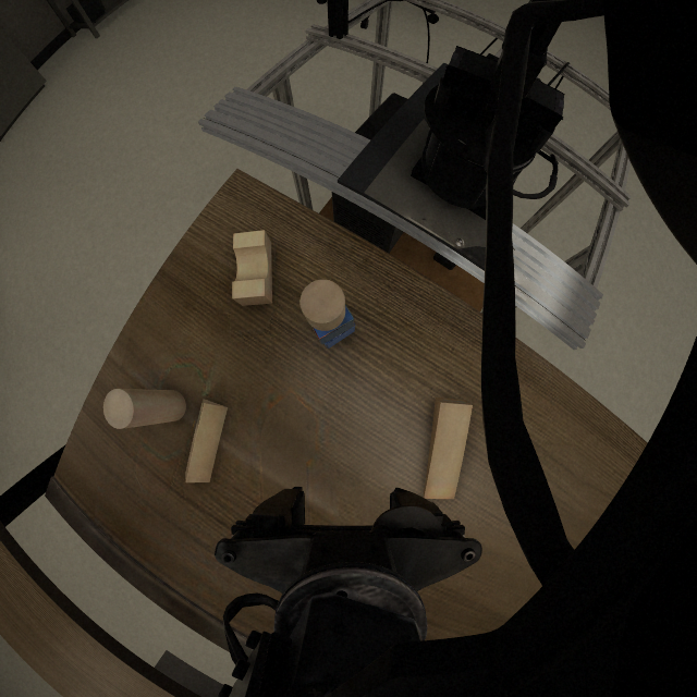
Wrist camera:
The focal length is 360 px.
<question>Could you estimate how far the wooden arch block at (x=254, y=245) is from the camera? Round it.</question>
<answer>approx. 29 centimeters</answer>
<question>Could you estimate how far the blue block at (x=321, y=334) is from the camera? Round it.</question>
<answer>approx. 25 centimeters</answer>
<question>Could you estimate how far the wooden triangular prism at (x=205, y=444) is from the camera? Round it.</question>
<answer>approx. 29 centimeters</answer>
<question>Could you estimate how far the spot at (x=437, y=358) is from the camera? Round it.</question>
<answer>approx. 31 centimeters</answer>
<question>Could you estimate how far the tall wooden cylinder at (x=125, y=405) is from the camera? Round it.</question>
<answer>approx. 22 centimeters</answer>
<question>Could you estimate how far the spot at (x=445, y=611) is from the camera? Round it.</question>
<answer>approx. 28 centimeters</answer>
